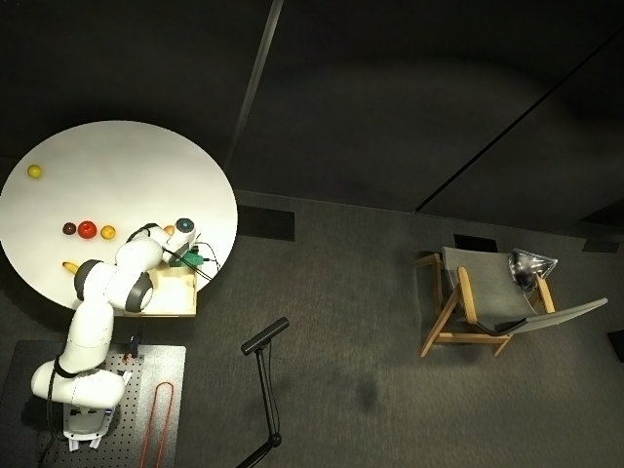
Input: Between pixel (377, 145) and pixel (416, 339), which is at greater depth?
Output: Pixel (416, 339)
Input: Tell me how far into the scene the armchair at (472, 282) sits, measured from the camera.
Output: 2.89m
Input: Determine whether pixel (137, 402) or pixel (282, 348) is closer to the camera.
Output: Pixel (137, 402)
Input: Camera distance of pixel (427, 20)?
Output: 1.80m
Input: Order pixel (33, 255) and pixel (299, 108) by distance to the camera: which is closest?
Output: Pixel (33, 255)
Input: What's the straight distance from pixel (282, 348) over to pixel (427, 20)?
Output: 1.98m
